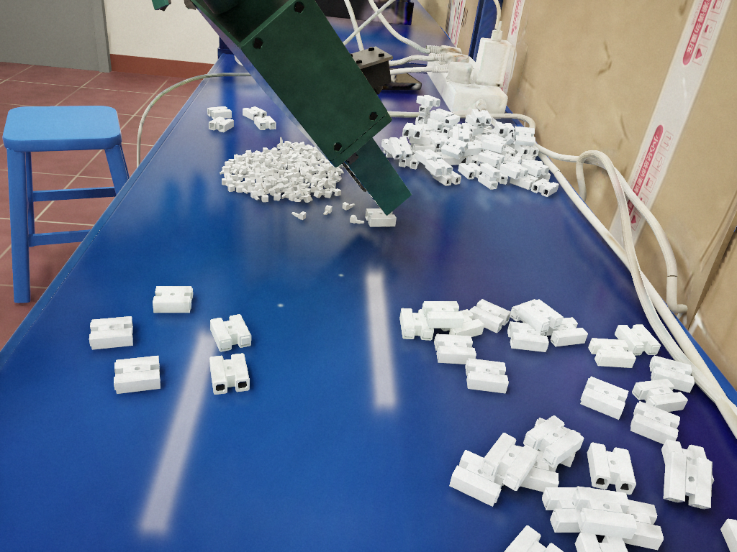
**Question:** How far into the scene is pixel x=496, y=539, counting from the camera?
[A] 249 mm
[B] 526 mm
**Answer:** A

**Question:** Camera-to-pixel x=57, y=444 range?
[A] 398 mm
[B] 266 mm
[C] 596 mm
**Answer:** B

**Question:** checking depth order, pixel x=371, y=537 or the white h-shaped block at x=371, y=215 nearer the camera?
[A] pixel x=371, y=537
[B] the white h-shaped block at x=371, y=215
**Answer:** A

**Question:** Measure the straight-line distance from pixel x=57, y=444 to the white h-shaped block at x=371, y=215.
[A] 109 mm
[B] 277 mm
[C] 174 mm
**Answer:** B

